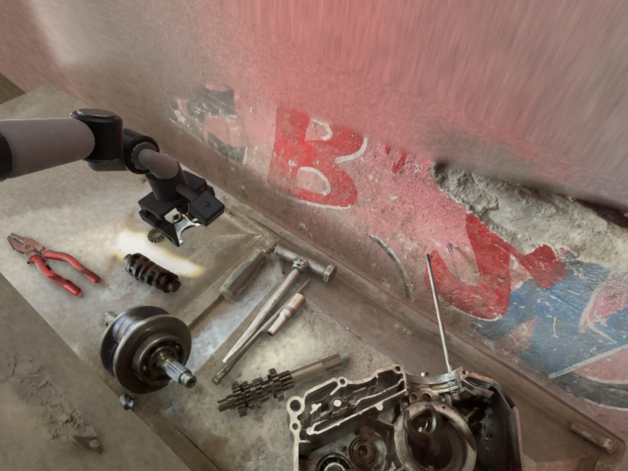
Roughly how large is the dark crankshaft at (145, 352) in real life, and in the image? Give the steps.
Actual span ≈ 12.9 cm
Edges: (140, 305), (151, 393)
Span in pixels = √((151 − 140)² + (393 − 305)²) = 89 px
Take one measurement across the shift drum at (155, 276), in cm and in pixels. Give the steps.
Actual span ≈ 11.9 cm
Edges: (123, 257), (178, 290)
Span in pixels = √((178 − 123)² + (290 − 257)²) = 64 px
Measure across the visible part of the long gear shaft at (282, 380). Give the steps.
Actual span ≈ 20.8 cm
Edges: (218, 407), (349, 354)
Span in pixels = √((349 − 218)² + (407 − 354)²) = 141 px
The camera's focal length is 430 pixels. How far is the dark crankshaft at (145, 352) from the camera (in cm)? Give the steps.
Distance = focal length × actual span / span in pixels = 430 × 12.9 / 89 = 62.3 cm
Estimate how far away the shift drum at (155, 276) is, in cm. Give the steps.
Distance = focal length × actual span / span in pixels = 430 × 11.9 / 64 = 80.0 cm
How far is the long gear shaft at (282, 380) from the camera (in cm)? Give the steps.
Distance = focal length × actual span / span in pixels = 430 × 20.8 / 141 = 63.4 cm
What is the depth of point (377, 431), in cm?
59.6
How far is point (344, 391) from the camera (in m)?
0.562
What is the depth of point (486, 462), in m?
0.545
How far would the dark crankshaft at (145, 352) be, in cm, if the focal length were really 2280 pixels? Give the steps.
Distance = focal length × actual span / span in pixels = 2280 × 12.9 / 89 = 330.5 cm
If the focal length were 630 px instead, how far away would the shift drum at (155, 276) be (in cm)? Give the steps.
Distance = focal length × actual span / span in pixels = 630 × 11.9 / 64 = 117.1 cm
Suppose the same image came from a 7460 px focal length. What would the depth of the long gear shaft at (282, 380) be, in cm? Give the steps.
Distance = focal length × actual span / span in pixels = 7460 × 20.8 / 141 = 1100.5 cm
